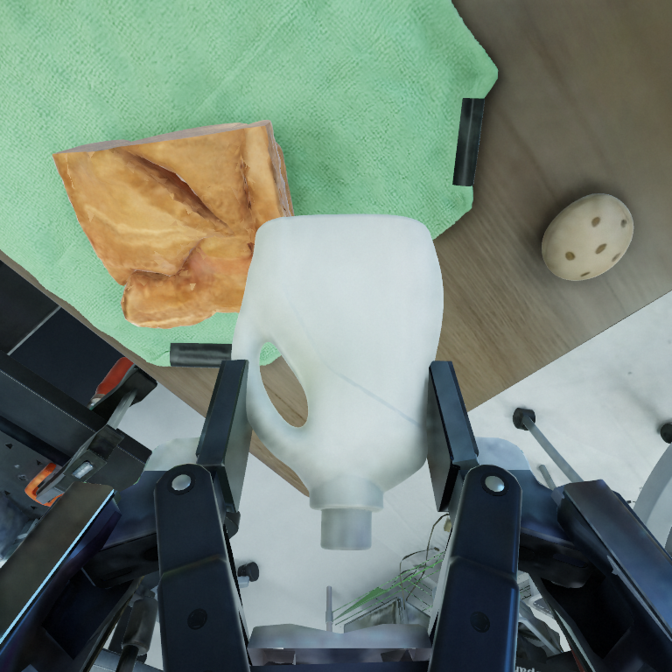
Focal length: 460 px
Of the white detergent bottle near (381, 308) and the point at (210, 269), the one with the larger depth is the point at (210, 269).
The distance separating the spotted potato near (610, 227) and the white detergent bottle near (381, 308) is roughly 214 millimetres.
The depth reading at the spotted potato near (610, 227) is 273 millimetres.
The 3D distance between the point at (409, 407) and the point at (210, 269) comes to 165 millimetres.
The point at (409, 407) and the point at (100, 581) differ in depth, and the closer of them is the point at (100, 581).
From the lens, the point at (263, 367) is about 353 millimetres away.
